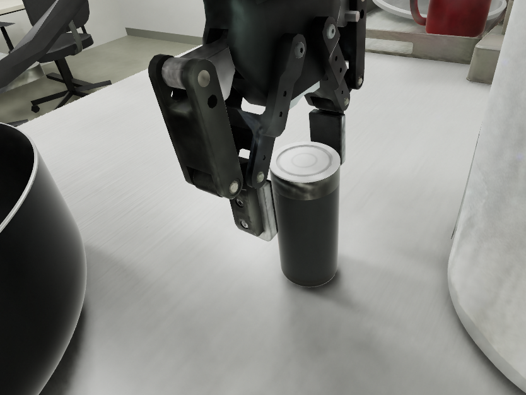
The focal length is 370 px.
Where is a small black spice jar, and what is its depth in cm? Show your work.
Position in the image: (304, 247)
Edges: (277, 237), (338, 234)
Size in pixels = sqrt((338 - 277)**2 + (237 - 234)**2) = 61 px
Actual size ~ 3.8 cm
Depth = focal length * actual size / size in pixels = 370 * 3.8 / 61 = 23.0 cm
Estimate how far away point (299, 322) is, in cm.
23.0
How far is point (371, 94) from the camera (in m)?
0.47
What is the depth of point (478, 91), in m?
0.45
